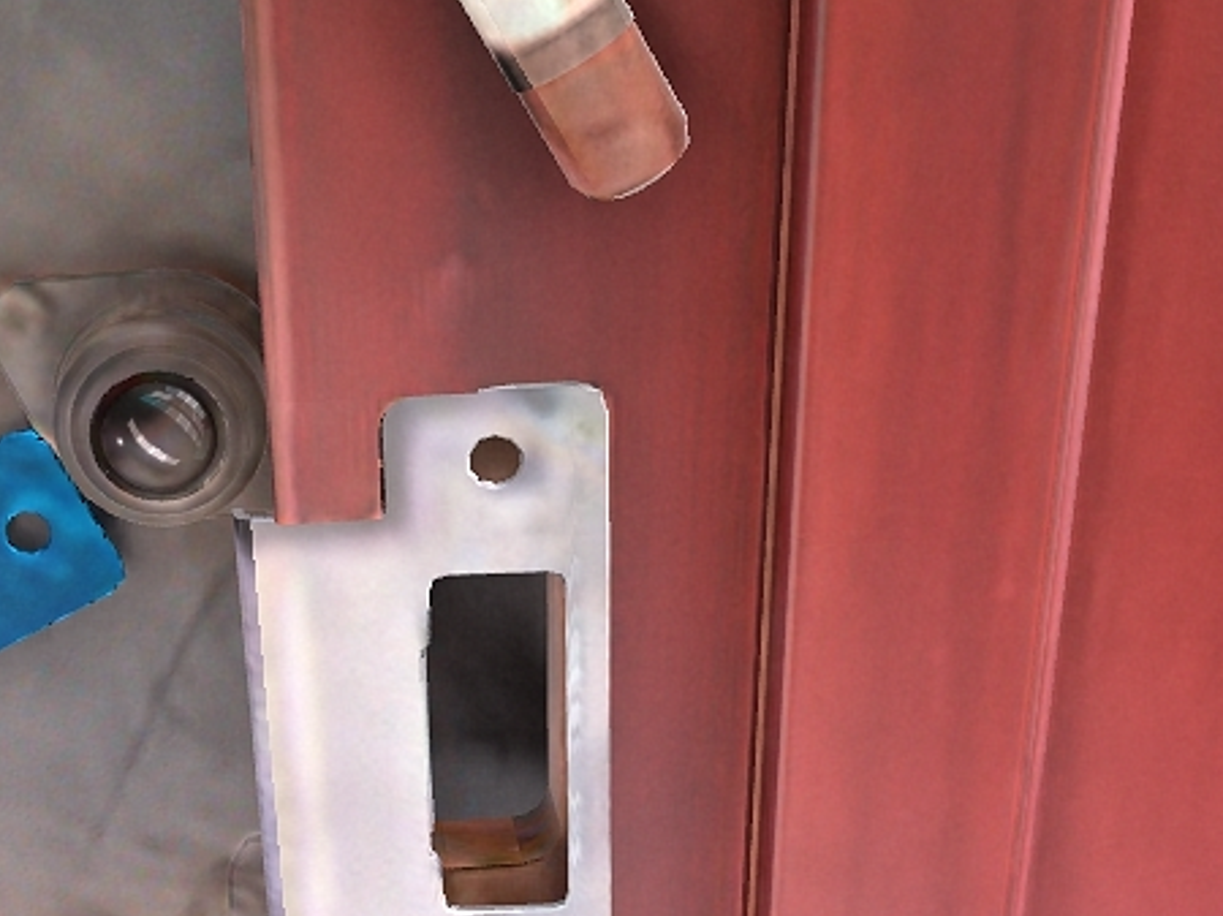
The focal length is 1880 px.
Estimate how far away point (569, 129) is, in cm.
17.1
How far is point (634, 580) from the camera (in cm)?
20.2
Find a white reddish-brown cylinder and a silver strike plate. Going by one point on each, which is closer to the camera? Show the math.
White reddish-brown cylinder: at (591, 129), depth ≈ 17.0 cm
Silver strike plate: at (343, 716), depth ≈ 20.7 cm
Comparison: 17.0 < 20.7
Closer: white reddish-brown cylinder
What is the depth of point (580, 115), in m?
0.17
